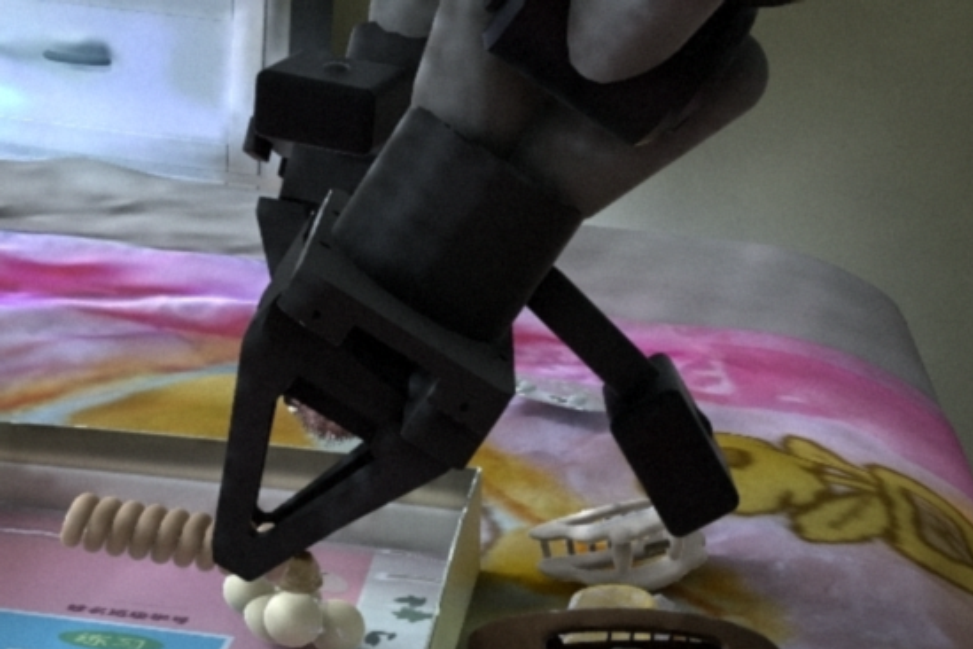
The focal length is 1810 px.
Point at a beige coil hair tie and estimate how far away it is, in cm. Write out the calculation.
Position in the image: (190, 539)
Opposite edges: (65, 519), (210, 543)
Size in pixels = √((210 - 65)² + (543 - 519)²) = 147 px
Actual size ≈ 4.2 cm
Depth = focal length · actual size / size in pixels = 1810 · 4.2 / 147 = 51.7 cm
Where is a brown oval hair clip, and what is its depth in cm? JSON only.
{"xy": [498, 648], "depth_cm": 60.8}
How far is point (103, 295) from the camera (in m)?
1.11
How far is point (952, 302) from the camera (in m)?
2.23
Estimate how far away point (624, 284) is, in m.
1.31
